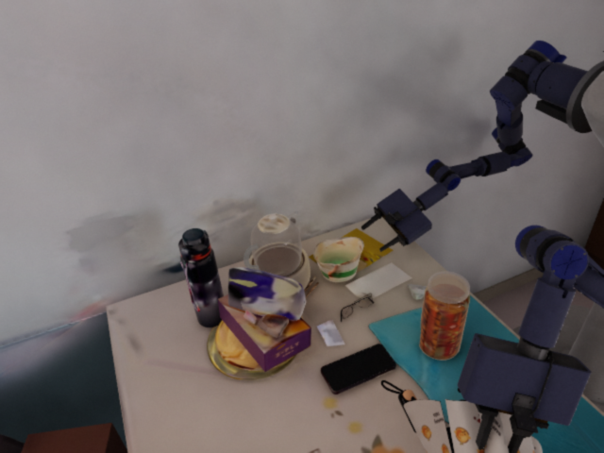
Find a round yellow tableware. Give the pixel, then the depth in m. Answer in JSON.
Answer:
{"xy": [219, 361], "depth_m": 1.142}

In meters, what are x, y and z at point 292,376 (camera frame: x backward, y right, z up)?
(-1.103, -0.024, -0.357)

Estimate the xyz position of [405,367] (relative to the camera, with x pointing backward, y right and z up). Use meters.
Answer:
(-1.098, 0.245, -0.335)

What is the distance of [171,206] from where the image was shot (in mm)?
1276

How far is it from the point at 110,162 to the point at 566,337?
160.6 cm

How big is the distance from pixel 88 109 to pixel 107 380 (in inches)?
33.93

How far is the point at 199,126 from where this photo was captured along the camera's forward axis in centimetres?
119.0

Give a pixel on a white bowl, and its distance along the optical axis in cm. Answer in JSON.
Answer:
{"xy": [346, 252], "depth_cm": 141.0}

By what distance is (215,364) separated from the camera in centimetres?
113.1

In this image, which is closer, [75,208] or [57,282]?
[75,208]

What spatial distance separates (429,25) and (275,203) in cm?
68.0

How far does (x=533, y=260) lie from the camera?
632mm

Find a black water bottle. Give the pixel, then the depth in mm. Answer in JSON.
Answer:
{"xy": [192, 246], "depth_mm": 1091}

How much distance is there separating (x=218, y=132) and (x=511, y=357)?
2.923 feet

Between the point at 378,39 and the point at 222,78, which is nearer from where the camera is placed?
the point at 222,78

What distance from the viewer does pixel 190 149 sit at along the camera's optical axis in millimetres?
1212

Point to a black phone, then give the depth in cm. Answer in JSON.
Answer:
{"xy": [366, 363], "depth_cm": 110.3}

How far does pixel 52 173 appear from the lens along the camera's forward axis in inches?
43.20

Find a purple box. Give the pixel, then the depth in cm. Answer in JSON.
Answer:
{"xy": [267, 352], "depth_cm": 104.3}

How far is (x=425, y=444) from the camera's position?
77.9 centimetres

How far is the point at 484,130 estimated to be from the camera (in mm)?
1641

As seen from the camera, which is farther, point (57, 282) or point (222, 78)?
point (57, 282)
